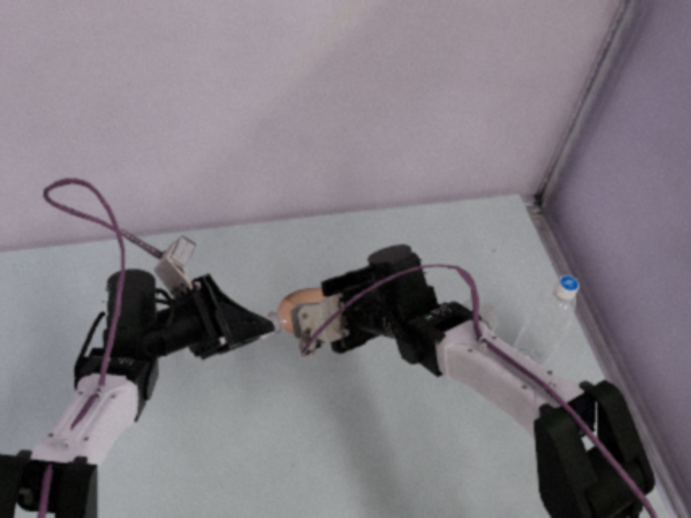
- From the camera, how far is the clear bottle at (539, 332)?
- 46.0 in
- What's farther from the viewpoint: pixel (306, 515) or pixel (428, 339)?
- Pixel (306, 515)
- whats closer to the camera pixel (599, 316) or pixel (649, 191)
- Pixel (649, 191)
